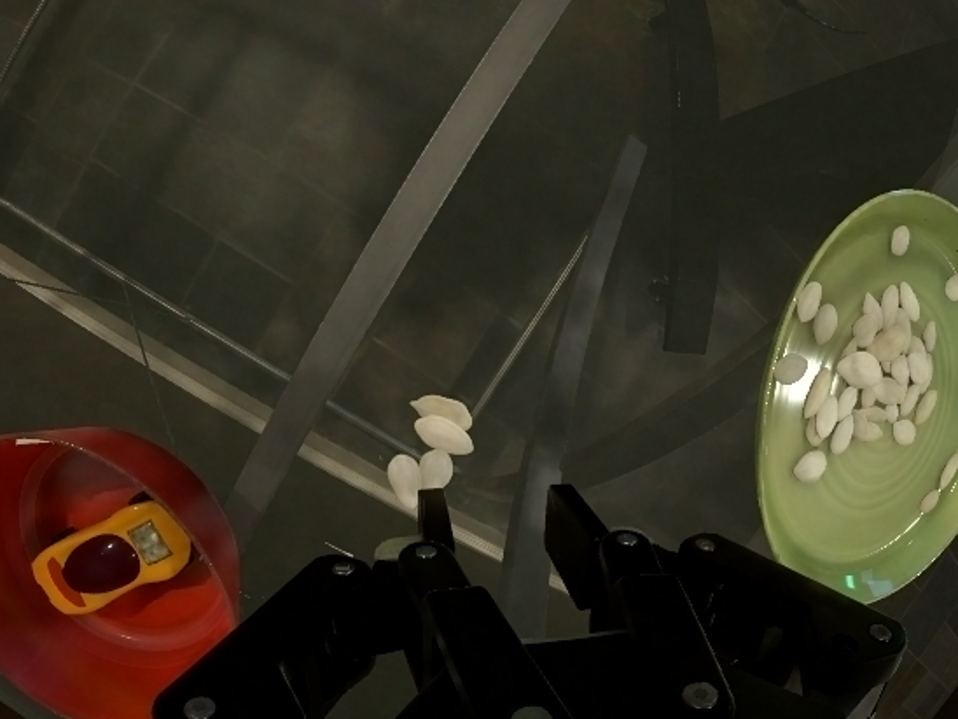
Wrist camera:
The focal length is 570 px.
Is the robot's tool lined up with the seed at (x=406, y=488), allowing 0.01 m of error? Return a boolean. false
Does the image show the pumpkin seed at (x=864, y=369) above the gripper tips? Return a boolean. True.
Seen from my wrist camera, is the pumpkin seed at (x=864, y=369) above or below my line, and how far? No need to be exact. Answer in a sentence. In the gripper's frame, the pumpkin seed at (x=864, y=369) sits relative to its pointing line, up or down, at 0.04 m up.
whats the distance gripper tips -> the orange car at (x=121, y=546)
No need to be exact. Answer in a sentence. From the fingertips, the distance to the orange car at (x=121, y=546) comes to 0.13 m.
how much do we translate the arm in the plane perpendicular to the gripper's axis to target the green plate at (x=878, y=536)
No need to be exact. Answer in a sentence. The sideways and vertical offset from the gripper's axis to the green plate is 0.21 m right and 0.04 m down.
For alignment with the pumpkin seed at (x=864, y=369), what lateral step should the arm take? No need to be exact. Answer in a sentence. The lateral move that lines the hand up with the pumpkin seed at (x=864, y=369) is 0.16 m right.
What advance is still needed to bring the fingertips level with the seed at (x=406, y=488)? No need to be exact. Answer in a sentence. The gripper's remaining advance to be level with the seed at (x=406, y=488) is 0.03 m.
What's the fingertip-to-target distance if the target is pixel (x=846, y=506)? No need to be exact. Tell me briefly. Pixel (x=846, y=506) lies roughly 0.18 m from the fingertips.
